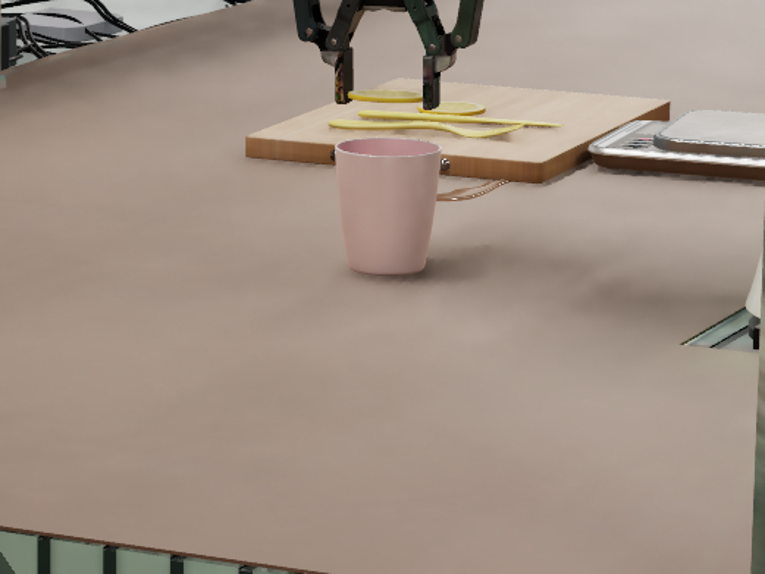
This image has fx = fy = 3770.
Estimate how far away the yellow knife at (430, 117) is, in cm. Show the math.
Physical size ≈ 17.2 cm
Opposite edges: (358, 113), (563, 125)
Size in pixels = sqrt((563 - 358)^2 + (125 - 113)^2) = 205 px
Distance from the camera = focal length * physical size / size in pixels = 3770 * 17.2 / 205 = 316.3 cm
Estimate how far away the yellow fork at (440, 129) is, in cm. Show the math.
Physical size ≈ 15.1 cm
Opposite edges: (332, 126), (512, 131)
Size in pixels = sqrt((512 - 332)^2 + (131 - 126)^2) = 180 px
Distance from the camera = focal length * physical size / size in pixels = 3770 * 15.1 / 180 = 316.3 cm
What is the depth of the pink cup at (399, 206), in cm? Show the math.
Physical size ≈ 6.6 cm
Opposite edges: (339, 206), (434, 206)
Size in pixels = 434 - 339 = 95 px
Distance from the camera = focal length * physical size / size in pixels = 3770 * 6.6 / 95 = 261.9 cm
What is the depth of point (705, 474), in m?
2.123
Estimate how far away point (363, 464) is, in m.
2.133
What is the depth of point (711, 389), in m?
2.319
